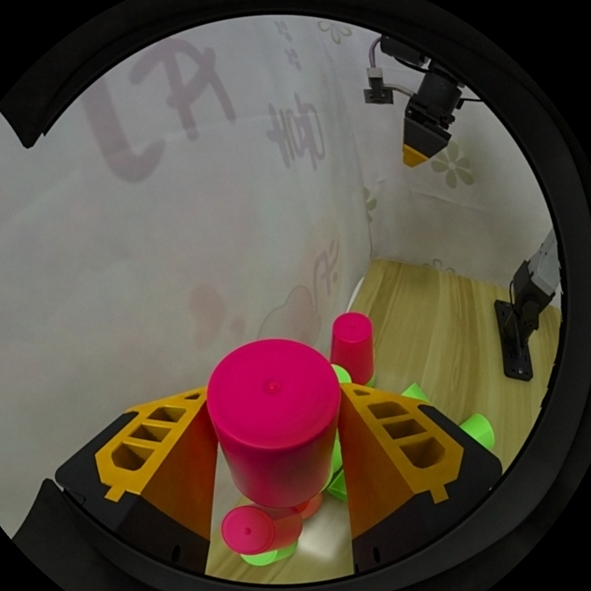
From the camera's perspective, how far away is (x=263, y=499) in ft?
0.272

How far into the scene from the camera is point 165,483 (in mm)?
38

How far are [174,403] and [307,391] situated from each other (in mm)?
46

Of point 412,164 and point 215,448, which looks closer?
point 215,448

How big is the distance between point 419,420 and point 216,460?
7.6 cm

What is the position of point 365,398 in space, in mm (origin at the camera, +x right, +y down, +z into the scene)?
(24, 34, 74)

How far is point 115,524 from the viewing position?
18mm

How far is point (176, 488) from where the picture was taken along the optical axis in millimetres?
42

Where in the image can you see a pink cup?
(259, 391)

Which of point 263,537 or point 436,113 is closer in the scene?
point 263,537

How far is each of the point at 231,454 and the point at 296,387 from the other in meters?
0.031

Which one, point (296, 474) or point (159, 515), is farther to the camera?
point (296, 474)

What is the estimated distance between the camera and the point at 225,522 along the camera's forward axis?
113 millimetres

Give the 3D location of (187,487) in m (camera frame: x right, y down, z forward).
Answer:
(-0.030, 0.055, 0.048)

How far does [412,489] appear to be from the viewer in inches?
1.24

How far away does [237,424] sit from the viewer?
5.8 cm

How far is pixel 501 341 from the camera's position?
0.346 meters

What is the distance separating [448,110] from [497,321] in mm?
411
